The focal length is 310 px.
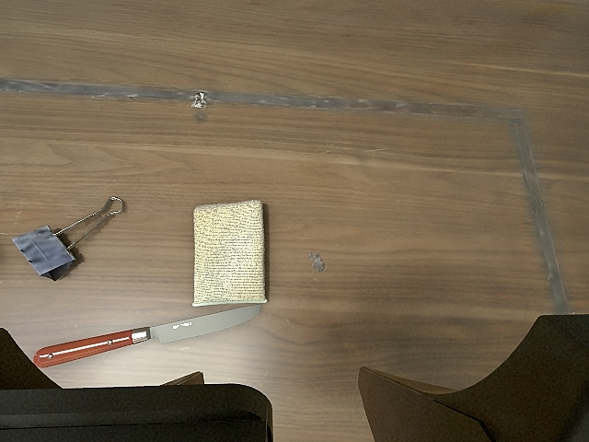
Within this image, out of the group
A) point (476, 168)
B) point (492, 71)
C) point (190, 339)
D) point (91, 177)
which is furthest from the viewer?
point (492, 71)

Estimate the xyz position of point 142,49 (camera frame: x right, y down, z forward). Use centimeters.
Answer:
(-20.7, -23.3, 41.6)

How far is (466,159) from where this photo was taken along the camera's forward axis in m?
0.39

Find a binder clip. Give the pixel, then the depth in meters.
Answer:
(51, 257), 0.303 meters

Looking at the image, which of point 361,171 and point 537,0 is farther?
point 537,0

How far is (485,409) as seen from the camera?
62 mm

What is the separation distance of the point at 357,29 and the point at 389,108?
5.56 inches

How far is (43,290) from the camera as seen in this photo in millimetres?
311

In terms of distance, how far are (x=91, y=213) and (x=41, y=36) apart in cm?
27.7

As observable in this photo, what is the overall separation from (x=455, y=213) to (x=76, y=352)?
423 millimetres

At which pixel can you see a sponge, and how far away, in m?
[218, 259], 0.311 m

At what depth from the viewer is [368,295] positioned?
0.33 metres

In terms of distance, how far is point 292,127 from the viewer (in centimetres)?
39.1

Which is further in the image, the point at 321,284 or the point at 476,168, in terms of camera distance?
the point at 476,168

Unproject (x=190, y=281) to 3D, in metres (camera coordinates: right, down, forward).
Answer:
(-0.110, 0.063, 0.323)

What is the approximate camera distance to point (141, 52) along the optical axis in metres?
0.41

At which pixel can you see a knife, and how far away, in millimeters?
[167, 333], 301 millimeters

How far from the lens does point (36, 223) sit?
13.10 inches

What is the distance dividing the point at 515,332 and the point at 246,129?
15.04 inches

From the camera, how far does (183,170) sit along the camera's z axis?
0.36m
